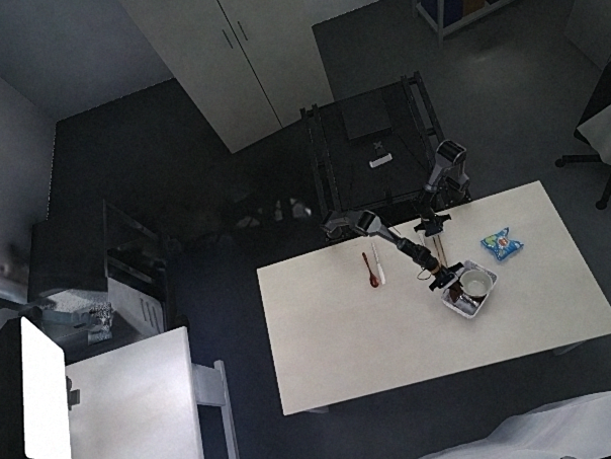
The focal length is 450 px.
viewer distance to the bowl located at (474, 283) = 2.0 metres.
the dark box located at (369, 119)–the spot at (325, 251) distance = 0.8 metres.
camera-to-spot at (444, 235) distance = 2.1 metres.
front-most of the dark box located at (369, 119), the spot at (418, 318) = The spot at (418, 318).
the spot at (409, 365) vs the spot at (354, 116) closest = The spot at (409, 365).
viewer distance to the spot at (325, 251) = 2.2 metres.
